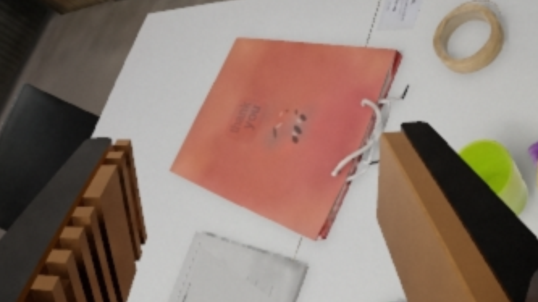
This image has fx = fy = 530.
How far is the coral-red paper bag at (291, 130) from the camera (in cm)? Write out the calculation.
Actual span ≈ 29.7 cm
Edge pixels: (251, 211), (334, 45)
Span in the image = √((334 − 251)² + (211 − 45)²) = 186 px
Distance from the camera = focal length × actual span ÷ span in the image = 530 × 29.7 ÷ 186 = 84.6 cm
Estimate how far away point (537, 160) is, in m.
0.516
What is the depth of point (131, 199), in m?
0.067
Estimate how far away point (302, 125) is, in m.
0.810
